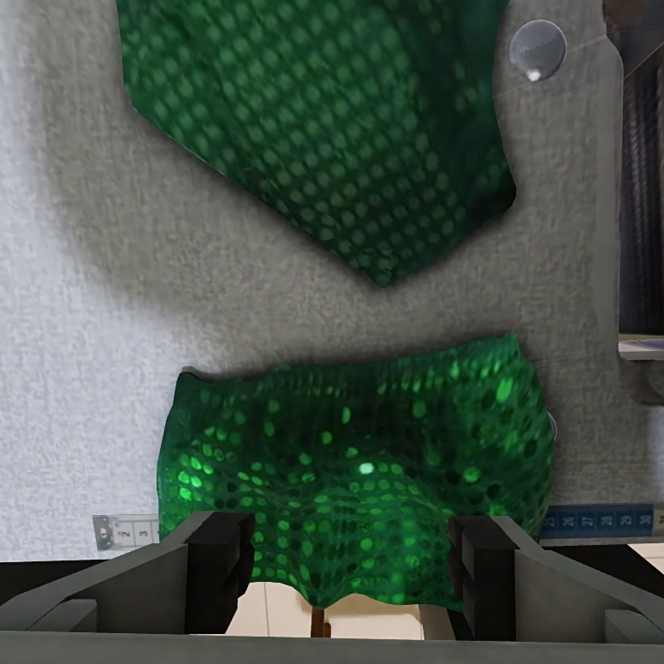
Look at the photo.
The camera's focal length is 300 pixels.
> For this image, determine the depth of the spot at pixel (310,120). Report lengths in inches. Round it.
Estimated at 5in.
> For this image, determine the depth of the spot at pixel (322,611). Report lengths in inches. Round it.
Estimated at 27in.
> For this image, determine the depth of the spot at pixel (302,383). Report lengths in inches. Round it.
Estimated at 6in.
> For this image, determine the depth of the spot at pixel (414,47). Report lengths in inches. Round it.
Estimated at 5in.
